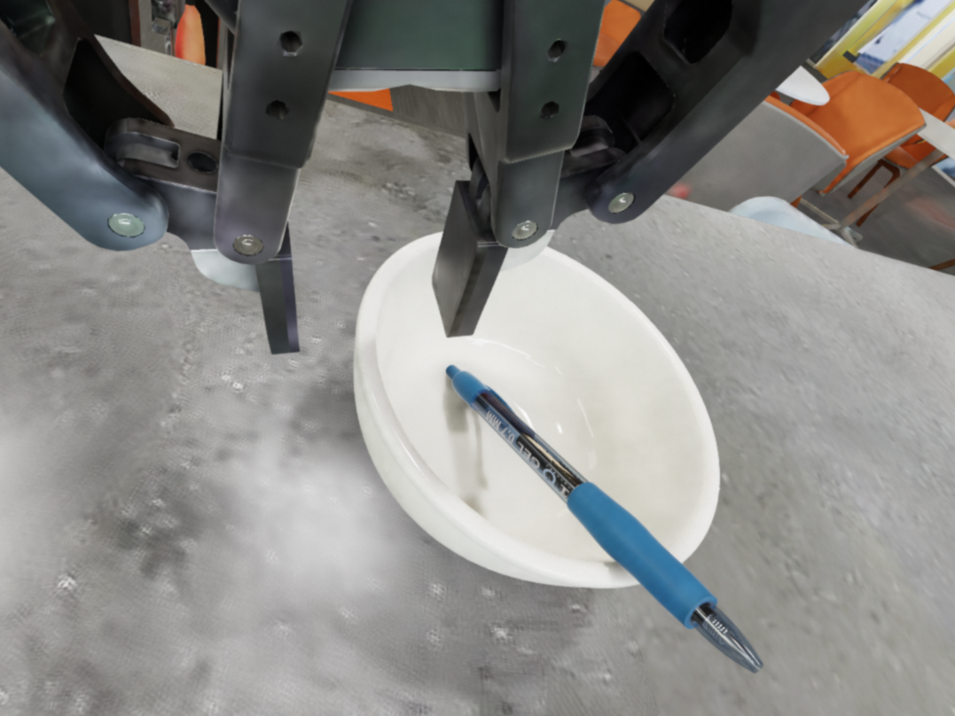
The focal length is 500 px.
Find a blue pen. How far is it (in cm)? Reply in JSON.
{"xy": [617, 527], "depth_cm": 13.0}
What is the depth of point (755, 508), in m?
0.249
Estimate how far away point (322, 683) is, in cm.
14.7
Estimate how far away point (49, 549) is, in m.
0.143
